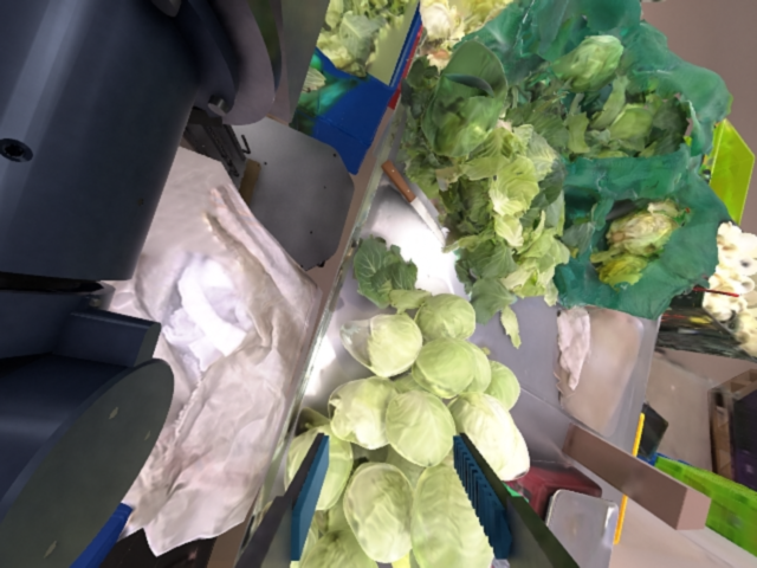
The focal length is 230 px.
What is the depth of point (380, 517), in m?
0.348
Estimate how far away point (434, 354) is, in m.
0.424
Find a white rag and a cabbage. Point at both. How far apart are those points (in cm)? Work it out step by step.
White rag: at (564, 361), depth: about 72.6 cm
Cabbage: at (388, 349), depth: about 41.9 cm
Offset across the image: about 57.2 cm
Depth offset = 72.6 - 41.9 = 30.7 cm
Straight-line distance = sqrt(offset across the image^2 + depth offset^2) = sqrt(57.2^2 + 30.7^2) = 64.9 cm
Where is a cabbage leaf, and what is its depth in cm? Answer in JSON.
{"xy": [442, 115], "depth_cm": 43.9}
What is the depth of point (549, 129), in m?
0.609
